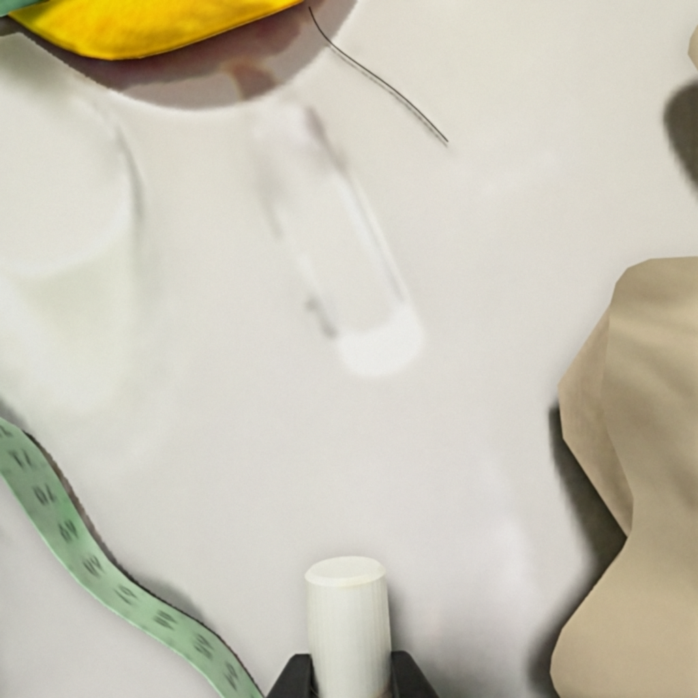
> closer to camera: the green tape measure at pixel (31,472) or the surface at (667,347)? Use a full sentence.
The green tape measure at pixel (31,472) and the surface at (667,347) differ in depth, and the closer of them is the surface at (667,347).
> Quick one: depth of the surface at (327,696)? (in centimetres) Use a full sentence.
The surface at (327,696) lies at roughly 9.0 centimetres from the camera.
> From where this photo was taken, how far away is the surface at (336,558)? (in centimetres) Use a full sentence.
The surface at (336,558) is at a depth of 10.3 centimetres.
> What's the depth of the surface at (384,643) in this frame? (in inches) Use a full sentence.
The surface at (384,643) lies at roughly 3.6 inches from the camera.
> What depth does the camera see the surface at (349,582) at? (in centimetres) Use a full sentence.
Relative to the camera, the surface at (349,582) sits at a depth of 9.1 centimetres.
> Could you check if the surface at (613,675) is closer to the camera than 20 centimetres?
Yes
